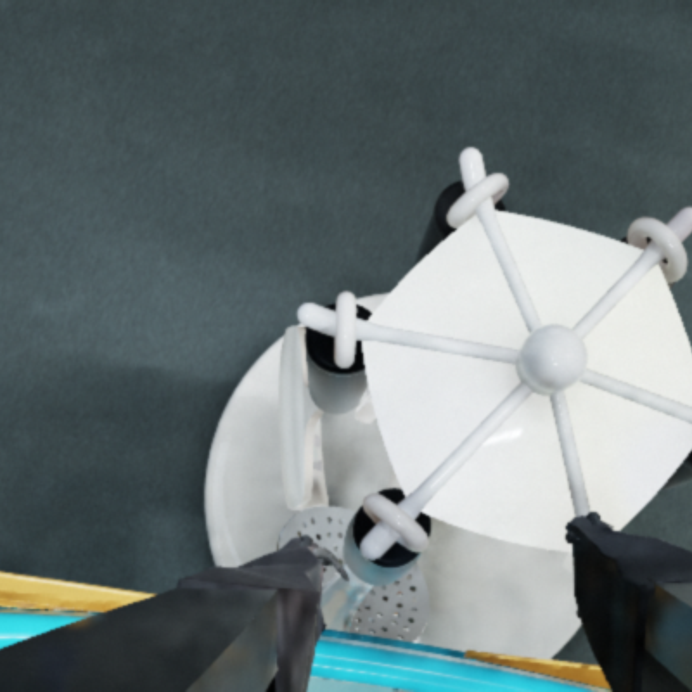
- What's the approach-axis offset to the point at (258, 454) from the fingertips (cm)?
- ~19.8 centimetres
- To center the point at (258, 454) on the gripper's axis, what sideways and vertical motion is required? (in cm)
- 5.7 centimetres left; 8.4 centimetres down
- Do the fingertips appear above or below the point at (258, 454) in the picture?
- below
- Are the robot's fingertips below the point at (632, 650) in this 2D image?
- no
